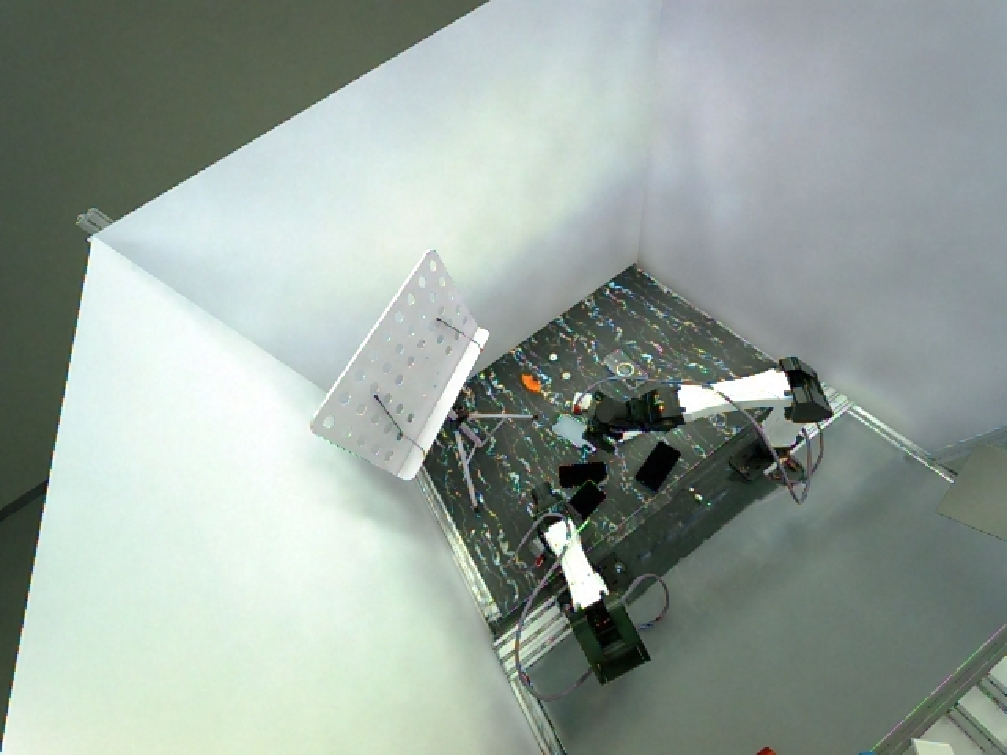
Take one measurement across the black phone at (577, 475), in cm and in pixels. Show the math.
True span ~ 14.4 cm
Endpoints: (558, 477), (607, 473)
Span in the image = sqrt((607 - 558)**2 + (477 - 473)**2) = 49 px
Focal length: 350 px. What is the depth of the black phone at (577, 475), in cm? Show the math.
Depth = focal length * true span / span in the image = 350 * 14.4 / 49 = 102.9 cm
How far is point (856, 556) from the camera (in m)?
0.836
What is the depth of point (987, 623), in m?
0.735
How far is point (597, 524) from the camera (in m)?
1.003
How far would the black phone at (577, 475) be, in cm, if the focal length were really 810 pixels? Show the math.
Depth = focal length * true span / span in the image = 810 * 14.4 / 49 = 238.0 cm
